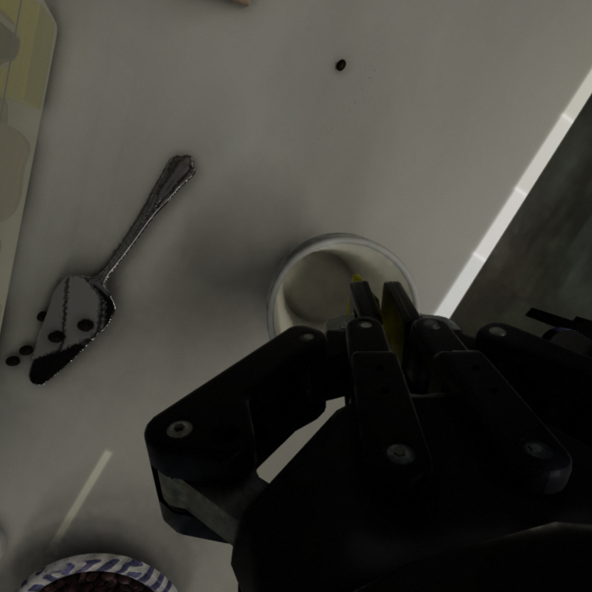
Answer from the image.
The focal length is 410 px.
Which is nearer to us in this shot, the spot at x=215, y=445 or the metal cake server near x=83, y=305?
The spot at x=215, y=445.

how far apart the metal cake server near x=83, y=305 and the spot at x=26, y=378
8.5 cm.

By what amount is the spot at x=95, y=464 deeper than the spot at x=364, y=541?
29.5 cm.

